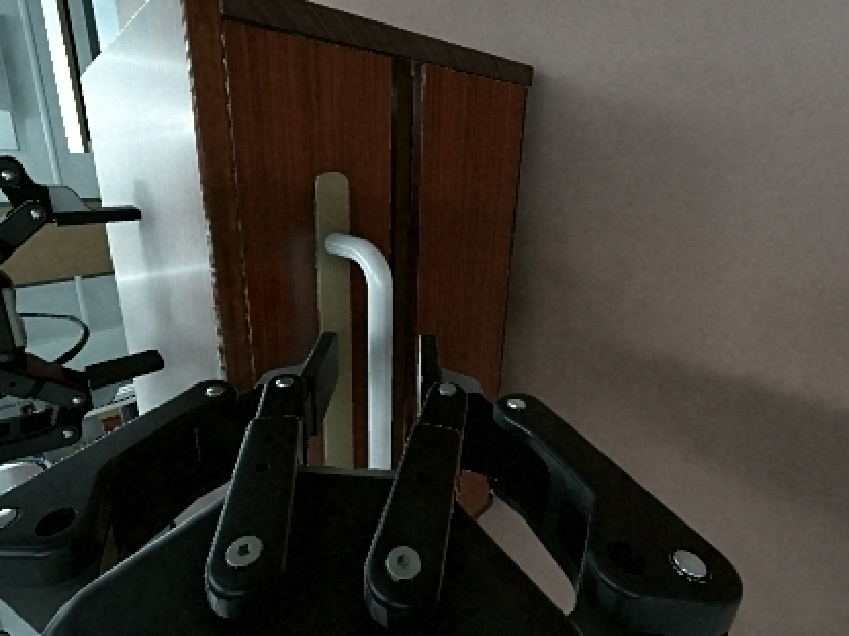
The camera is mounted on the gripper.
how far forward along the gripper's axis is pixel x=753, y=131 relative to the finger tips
0.059 m
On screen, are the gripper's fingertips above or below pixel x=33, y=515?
Above
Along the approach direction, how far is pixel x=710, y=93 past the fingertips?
0.073 m
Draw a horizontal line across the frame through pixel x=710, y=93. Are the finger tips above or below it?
Below
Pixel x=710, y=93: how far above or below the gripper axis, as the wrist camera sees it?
Up 0.107 m
